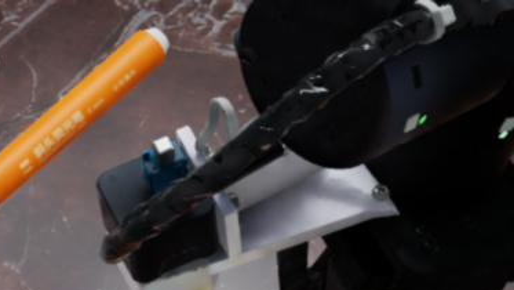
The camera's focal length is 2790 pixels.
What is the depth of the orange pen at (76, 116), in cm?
102.8
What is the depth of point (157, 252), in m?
0.888
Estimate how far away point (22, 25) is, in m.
1.179
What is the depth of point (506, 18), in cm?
80.1
